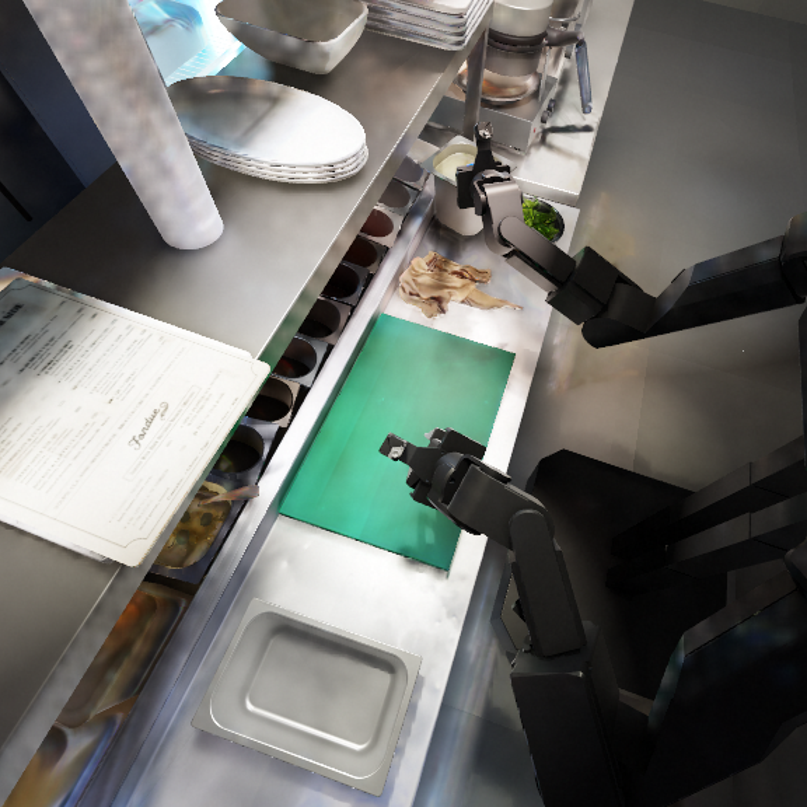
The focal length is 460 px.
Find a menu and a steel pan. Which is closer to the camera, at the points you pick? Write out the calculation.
Menu: at (10, 399), depth ≈ 39.0 cm
Steel pan: at (318, 694), depth ≈ 66.0 cm
Compare the depths: 39.0 < 66.0
Closer: menu
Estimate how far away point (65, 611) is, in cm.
33.9
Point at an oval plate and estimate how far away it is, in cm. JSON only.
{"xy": [257, 135], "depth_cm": 57.4}
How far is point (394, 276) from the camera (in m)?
0.998
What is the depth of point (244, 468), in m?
0.804
